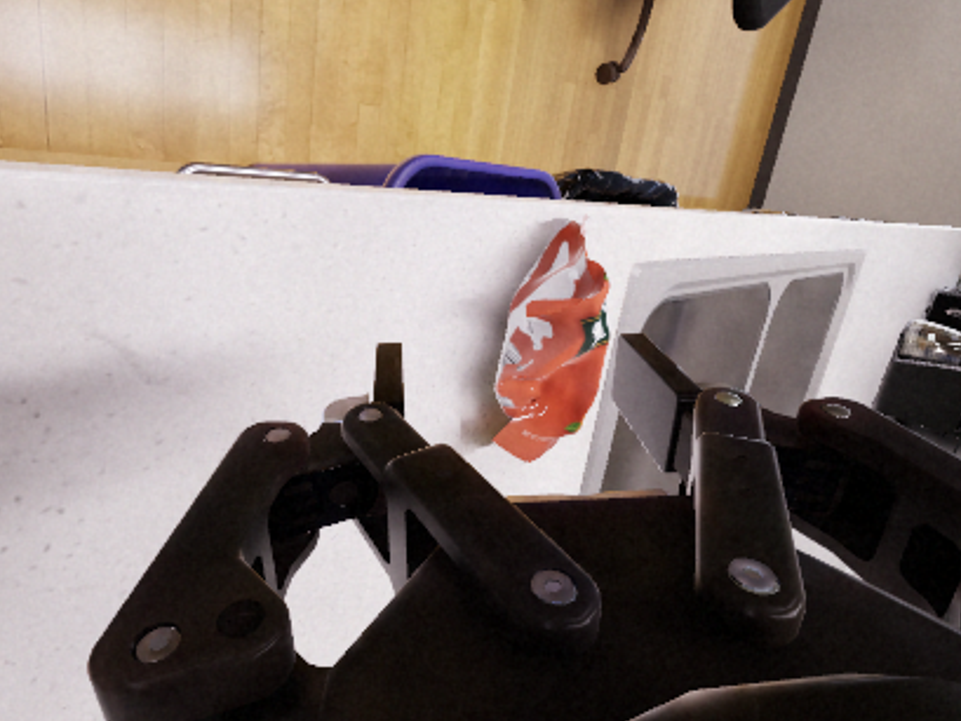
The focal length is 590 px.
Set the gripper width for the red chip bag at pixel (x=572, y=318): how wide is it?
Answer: That'd be about 0.057m.
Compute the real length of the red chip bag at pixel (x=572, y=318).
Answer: Around 0.145m long.
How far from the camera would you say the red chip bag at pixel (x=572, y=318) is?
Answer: The depth is 0.303m.
